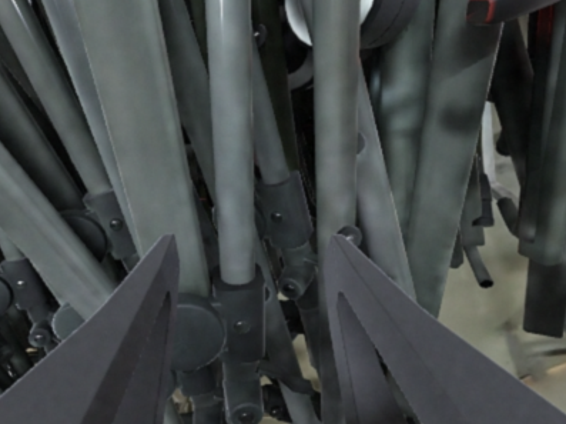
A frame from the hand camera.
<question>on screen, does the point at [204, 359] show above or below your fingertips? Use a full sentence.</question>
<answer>The point at [204, 359] appears below the fingertips in the 2D image.</answer>
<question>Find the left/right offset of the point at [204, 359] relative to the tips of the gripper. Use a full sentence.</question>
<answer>The lateral shift required before the jaws line up with the point at [204, 359] is 0.8 in to the left.</answer>
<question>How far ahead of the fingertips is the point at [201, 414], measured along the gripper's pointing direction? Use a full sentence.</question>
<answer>Looking down the gripper's axis, the fingertips are behind the point at [201, 414] by 0.2 in.</answer>
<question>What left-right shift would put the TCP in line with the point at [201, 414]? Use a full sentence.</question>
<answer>The left/right displacement of the point at [201, 414] relative to the tool tip is 1.1 in to the left.</answer>
